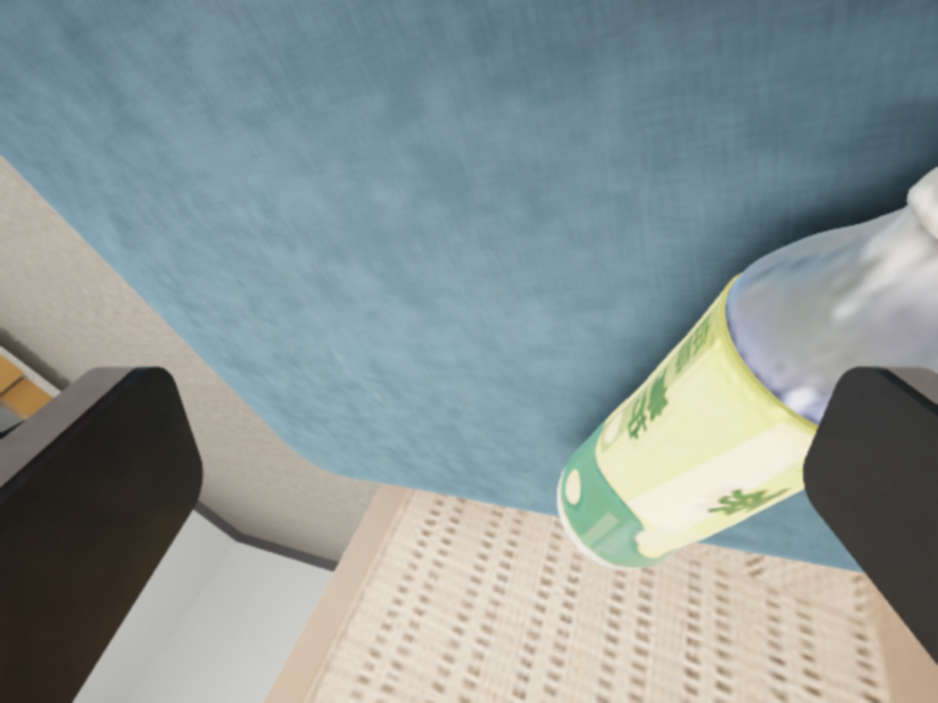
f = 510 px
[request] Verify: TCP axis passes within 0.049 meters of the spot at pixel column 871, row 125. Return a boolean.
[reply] False
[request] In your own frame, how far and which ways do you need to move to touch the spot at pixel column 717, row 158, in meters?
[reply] Right: 0.071 meters, up: 0.018 meters, forward: 0.102 meters.
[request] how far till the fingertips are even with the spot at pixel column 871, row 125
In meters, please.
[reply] Approx. 0.086 meters.
